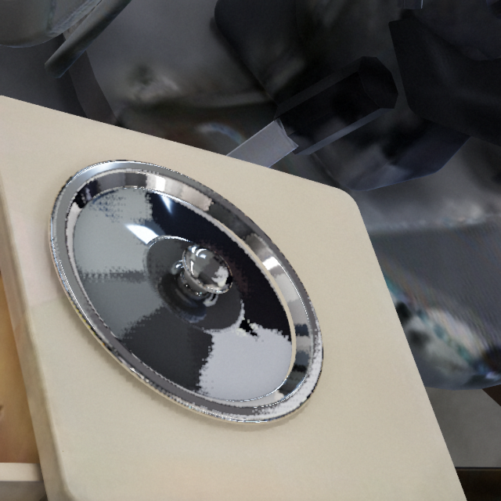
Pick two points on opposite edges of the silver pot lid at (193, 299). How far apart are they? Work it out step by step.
Physical size ≈ 9.8 cm
Opposite edges: (70, 176), (301, 407)
Apparent size = sqrt((301 - 70)^2 + (407 - 176)^2) = 327 px
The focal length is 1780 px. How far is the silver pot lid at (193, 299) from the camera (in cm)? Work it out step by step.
Depth = focal length * physical size / apparent size = 1780 * 9.8 / 327 = 53.3 cm
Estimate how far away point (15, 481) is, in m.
0.47
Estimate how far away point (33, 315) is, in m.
0.49
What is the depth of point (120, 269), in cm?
52.2
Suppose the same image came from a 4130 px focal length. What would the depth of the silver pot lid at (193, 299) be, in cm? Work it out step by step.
Depth = focal length * physical size / apparent size = 4130 * 9.8 / 327 = 123.8 cm
